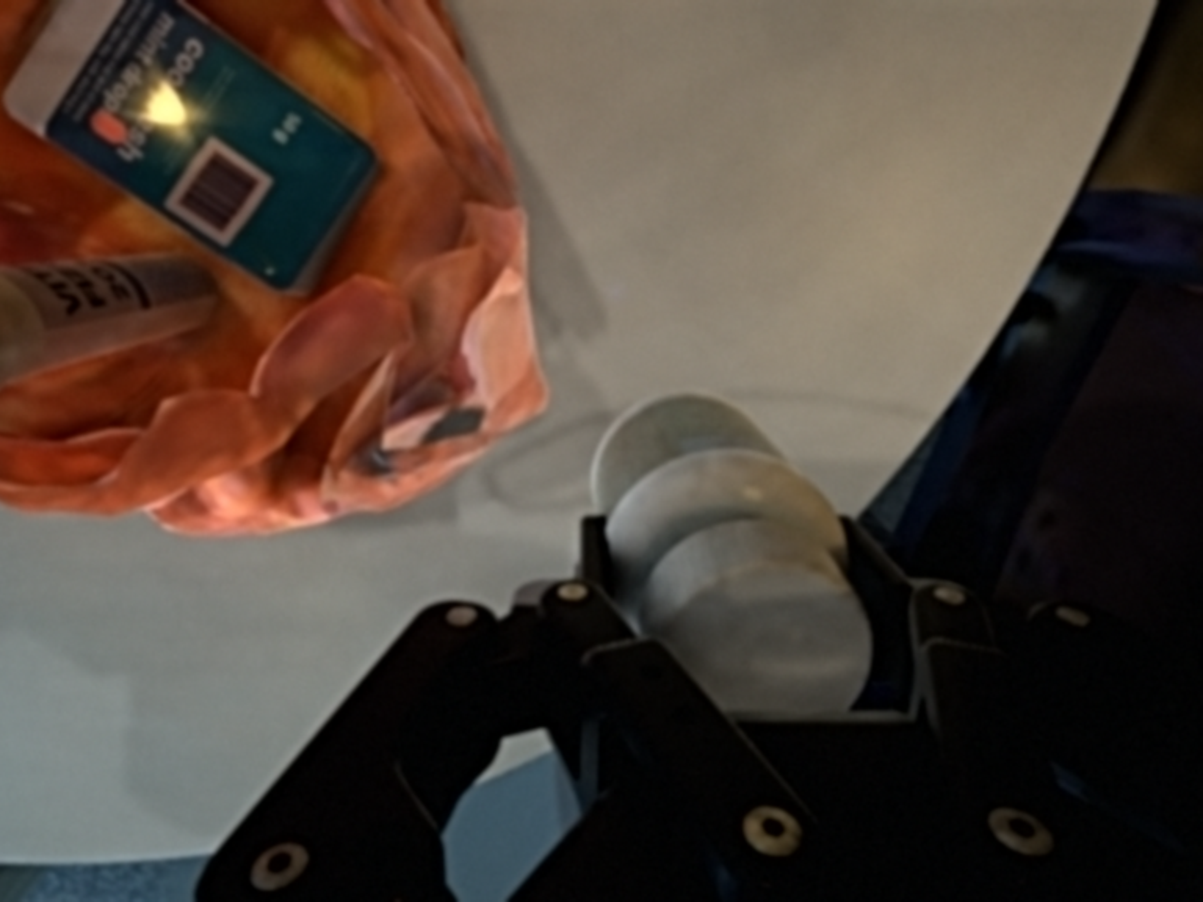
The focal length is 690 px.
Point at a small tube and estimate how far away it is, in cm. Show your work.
Position in the image: (188, 292)
Edge pixels: (97, 258), (105, 353)
Size in pixels = sqrt((105 - 97)^2 + (353 - 258)^2) = 95 px
Physical size ≈ 3.0 cm
Distance from the camera = focal length * physical size / size in pixels = 690 * 3.0 / 95 = 21.8 cm
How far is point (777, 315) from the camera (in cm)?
28.3
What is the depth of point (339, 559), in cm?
30.3
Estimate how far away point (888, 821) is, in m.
0.078
